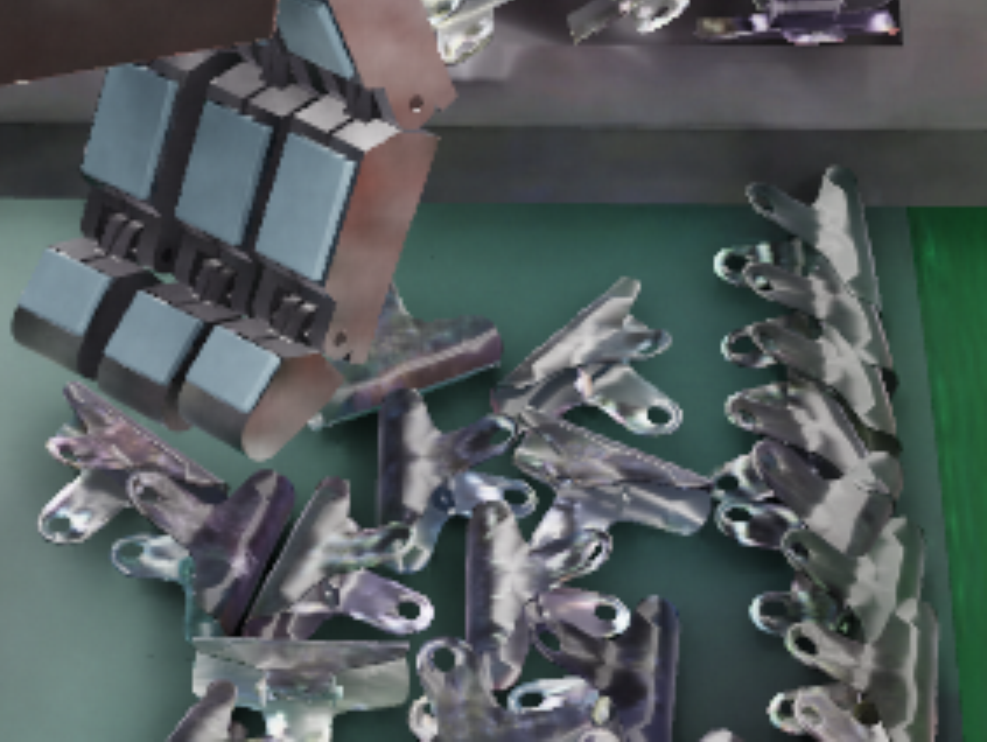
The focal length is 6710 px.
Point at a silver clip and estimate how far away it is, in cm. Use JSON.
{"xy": [292, 600], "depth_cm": 168.3}
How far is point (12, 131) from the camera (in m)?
1.809
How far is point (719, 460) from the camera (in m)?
1.737
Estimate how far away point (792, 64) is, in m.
1.810
